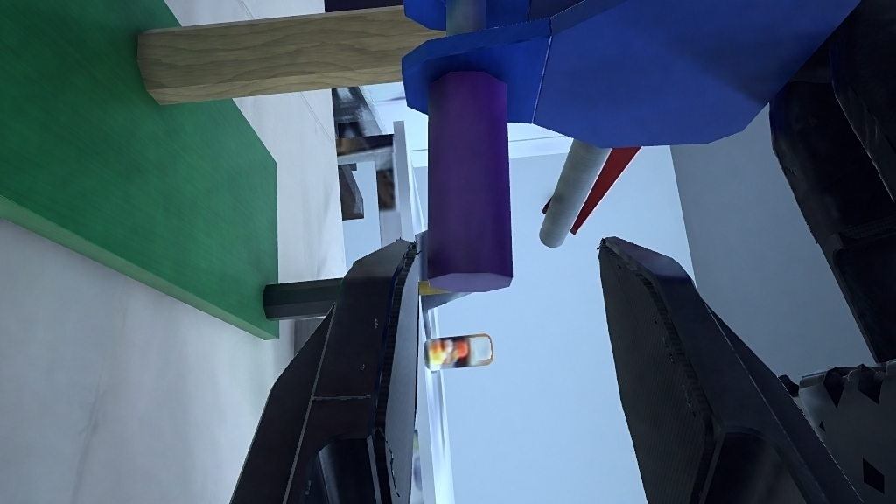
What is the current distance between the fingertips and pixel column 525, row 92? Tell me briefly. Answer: 3.5 centimetres.
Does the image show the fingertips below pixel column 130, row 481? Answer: Nope.
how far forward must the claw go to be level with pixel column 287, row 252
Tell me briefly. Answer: About 25.5 centimetres.
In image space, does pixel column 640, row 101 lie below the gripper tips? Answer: Nope.
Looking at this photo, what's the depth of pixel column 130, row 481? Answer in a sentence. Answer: It's about 19.8 centimetres away.
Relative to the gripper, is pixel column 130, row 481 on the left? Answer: yep
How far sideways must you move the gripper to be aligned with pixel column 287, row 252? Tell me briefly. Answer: Something like 12.2 centimetres to the left.
